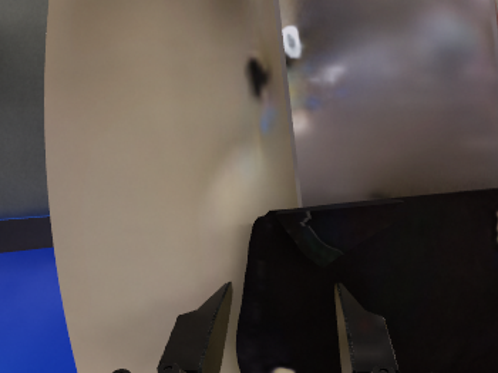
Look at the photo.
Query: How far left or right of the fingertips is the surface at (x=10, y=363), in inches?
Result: Left: 9.5 inches.
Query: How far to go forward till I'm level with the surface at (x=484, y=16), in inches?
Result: 3.1 inches.
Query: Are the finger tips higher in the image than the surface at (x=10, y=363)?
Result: Yes.
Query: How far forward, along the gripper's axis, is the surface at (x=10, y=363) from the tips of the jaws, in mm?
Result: 69 millimeters.
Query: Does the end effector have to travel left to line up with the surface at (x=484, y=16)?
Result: No.
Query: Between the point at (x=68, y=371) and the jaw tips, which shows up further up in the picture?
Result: The jaw tips.
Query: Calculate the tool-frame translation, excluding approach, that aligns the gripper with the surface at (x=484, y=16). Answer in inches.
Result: Right: 4.3 inches / up: 4.6 inches.
